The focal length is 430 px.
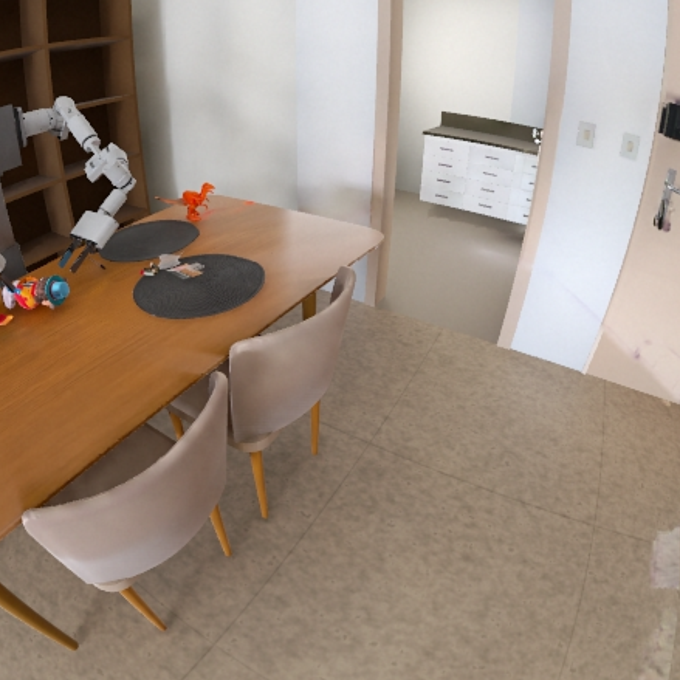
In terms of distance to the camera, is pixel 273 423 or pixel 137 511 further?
pixel 273 423

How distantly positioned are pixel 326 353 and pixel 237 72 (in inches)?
80.08

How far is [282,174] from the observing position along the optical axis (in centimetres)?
245.1

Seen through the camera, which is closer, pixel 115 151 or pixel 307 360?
pixel 307 360

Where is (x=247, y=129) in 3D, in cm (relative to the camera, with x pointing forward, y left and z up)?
(239.4, 56.8, 130.0)

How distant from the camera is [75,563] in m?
0.657

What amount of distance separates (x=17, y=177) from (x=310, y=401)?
2.329 meters

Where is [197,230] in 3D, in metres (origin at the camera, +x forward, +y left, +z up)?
(1.524, 0.538, 0.412)

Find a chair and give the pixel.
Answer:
[116, 538]

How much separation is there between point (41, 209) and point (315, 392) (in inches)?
90.99

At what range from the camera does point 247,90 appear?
224.1cm

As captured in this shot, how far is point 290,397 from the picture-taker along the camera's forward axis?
113.4cm

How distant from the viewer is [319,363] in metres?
1.153

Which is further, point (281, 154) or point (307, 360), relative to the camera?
point (281, 154)

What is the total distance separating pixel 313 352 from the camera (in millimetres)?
1087

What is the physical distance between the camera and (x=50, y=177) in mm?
2019

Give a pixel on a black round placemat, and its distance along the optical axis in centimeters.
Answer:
[200,291], 115.5 centimeters

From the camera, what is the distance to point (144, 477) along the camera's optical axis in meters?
0.629

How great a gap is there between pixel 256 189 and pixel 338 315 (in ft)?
6.018
